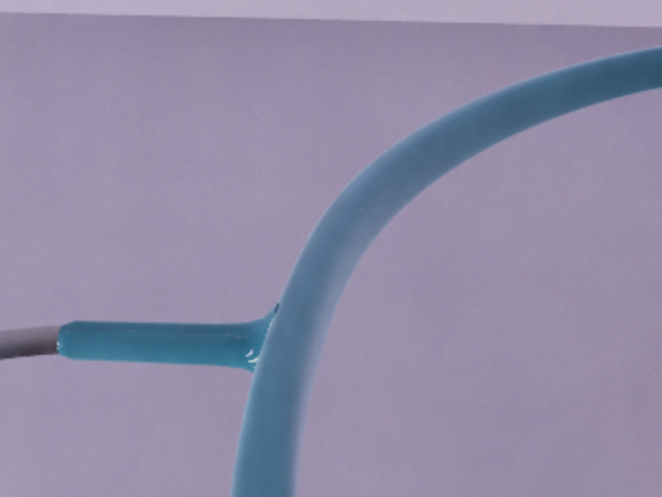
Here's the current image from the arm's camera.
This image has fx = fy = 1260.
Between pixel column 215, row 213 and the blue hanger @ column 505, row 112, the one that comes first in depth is the blue hanger @ column 505, row 112.
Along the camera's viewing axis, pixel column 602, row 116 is 49.3 cm out.
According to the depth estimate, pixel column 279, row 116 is 51.5 cm from the camera.
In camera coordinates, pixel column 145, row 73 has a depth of 53.0 cm.
